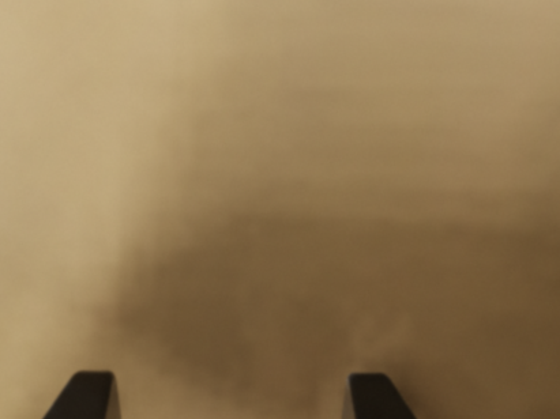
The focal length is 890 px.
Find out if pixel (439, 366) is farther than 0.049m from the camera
Yes.
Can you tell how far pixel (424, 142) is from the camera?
0.107m.
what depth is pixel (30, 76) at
0.124m.
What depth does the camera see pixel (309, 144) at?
0.112m.
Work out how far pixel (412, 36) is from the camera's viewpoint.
0.106m.
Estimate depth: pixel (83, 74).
0.121m.
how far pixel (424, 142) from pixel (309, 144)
0.014m.
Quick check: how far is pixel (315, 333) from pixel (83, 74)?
0.047m.
